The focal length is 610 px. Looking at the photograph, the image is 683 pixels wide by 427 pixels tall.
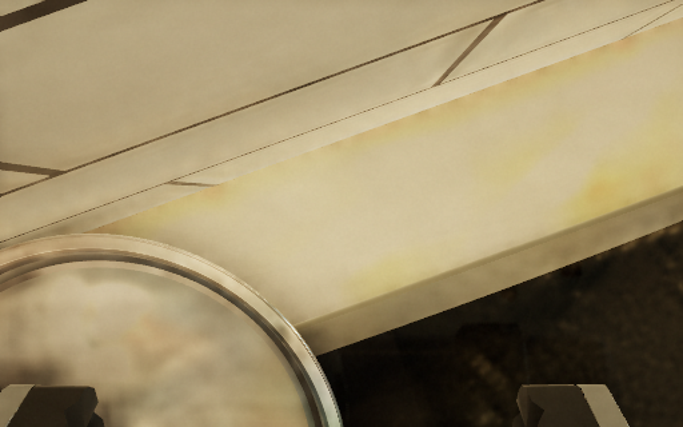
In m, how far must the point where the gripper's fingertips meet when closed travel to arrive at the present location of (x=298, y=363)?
0.008

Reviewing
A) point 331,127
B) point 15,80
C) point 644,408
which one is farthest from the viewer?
point 644,408

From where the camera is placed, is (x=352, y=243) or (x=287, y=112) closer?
(x=287, y=112)

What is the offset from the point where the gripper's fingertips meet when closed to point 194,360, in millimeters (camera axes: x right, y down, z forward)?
(-23, -7, 5)

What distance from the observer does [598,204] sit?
13.8 centimetres

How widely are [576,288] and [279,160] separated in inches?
2.84

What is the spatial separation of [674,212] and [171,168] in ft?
0.355

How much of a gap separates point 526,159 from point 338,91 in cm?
7.4

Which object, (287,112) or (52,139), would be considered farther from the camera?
(287,112)

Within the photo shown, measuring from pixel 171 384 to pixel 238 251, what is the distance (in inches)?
1.29

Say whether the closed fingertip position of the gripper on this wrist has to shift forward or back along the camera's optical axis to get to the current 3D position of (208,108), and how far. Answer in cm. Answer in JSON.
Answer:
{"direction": "back", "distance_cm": 5.3}

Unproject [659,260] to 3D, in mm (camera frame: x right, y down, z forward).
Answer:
(71, 11, 134)

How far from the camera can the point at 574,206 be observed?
0.138 m

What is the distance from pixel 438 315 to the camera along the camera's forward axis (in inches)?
5.31

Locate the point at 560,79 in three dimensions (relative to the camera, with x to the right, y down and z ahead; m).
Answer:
(0.050, -0.031, 0.138)

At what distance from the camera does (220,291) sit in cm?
11.5

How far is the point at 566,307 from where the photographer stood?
135 mm

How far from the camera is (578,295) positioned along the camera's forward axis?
0.442ft

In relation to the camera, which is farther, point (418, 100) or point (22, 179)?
point (418, 100)

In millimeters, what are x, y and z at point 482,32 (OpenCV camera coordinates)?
(17, -21, 72)

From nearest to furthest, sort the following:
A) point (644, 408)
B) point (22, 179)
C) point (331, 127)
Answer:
point (22, 179)
point (331, 127)
point (644, 408)

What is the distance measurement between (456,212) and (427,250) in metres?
0.011

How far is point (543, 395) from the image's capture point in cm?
10.5

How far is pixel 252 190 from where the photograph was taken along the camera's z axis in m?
0.139

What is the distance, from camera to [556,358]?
0.135m

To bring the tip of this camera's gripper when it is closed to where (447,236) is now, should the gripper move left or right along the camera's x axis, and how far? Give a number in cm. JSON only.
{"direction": "right", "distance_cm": 3.1}

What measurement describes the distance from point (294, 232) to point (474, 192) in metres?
0.042
